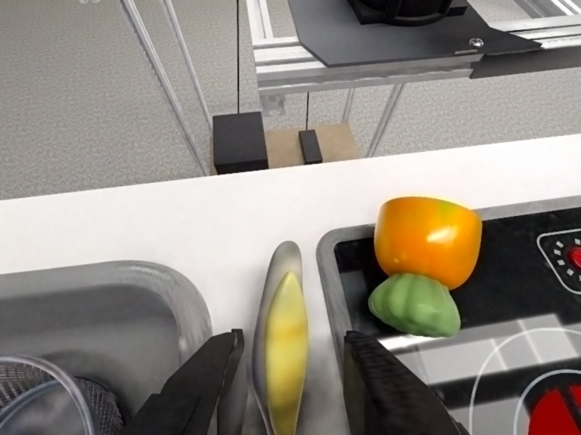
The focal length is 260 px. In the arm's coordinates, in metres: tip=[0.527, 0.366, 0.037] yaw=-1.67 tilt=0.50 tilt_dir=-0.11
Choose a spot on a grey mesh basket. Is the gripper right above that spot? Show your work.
Grey mesh basket: pixel (81, 401)
Spot straight below the gripper: (295, 361)
Gap right in the picture: about -0.088 m
Gap up in the picture: about -0.016 m
Picture right, in the arm's axes = (cos(yaw), sin(yaw)) = (cos(-1.67), sin(-1.67)) = (-0.099, -0.995)
Picture up, in the arm's axes = (-sin(yaw), cos(yaw)) = (0.995, -0.099)
Move = gap right * picture right + gap up * picture up = -0.088 * (-0.099, -0.995) + (-0.016) * (0.995, -0.099) = (-0.007, 0.089) m
Target = tip + move = (0.527, 0.366) + (-0.007, 0.089) = (0.520, 0.455) m
Distance to move = sqrt((-0.007)^2 + 0.089^2) = 0.089 m
Lined up (within 0.02 m)? 0.089 >= 0.02, so no
